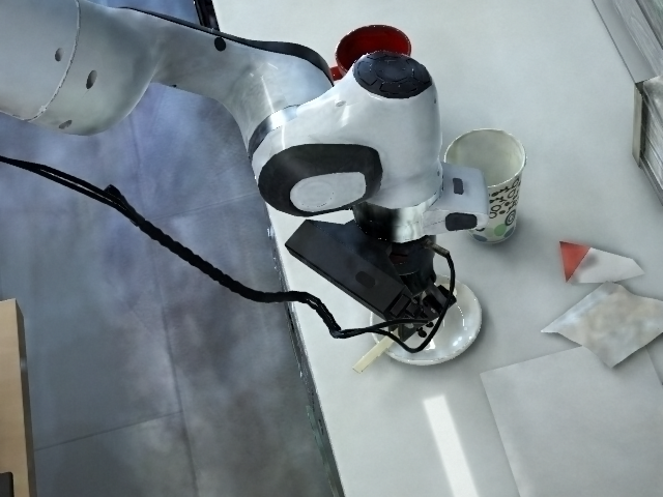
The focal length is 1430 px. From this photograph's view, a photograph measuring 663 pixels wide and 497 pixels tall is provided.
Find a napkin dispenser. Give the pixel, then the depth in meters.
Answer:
(636,153), 1.655 meters

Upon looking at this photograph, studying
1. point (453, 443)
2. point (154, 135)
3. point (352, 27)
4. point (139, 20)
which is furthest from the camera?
point (154, 135)

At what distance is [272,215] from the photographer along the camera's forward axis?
5.550ft

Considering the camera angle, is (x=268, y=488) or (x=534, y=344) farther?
(x=268, y=488)

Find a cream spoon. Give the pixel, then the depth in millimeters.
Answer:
(372, 352), 1505 millimeters

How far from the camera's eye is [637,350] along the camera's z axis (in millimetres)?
1500

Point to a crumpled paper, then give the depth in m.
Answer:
[615, 322], 1.523 m

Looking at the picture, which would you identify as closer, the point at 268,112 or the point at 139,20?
the point at 139,20

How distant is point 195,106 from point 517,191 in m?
1.611

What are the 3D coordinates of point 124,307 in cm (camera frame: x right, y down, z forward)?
(-39.6, 11.2, 275.0)

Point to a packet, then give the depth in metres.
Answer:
[584, 265], 1.572 metres

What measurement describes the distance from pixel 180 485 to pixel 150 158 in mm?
795

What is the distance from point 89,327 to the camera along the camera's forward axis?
2.730 metres

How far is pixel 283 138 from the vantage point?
1.266 meters

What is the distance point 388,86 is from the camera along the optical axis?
4.099 feet

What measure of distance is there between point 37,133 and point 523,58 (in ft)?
5.110

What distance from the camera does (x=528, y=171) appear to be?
66.18 inches

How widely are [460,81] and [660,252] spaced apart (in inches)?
14.22

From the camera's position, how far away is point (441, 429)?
147.4 cm

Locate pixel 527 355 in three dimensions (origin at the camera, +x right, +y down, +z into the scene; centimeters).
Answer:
(20.8, 11.3, 151.7)

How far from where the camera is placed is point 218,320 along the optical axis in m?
2.699
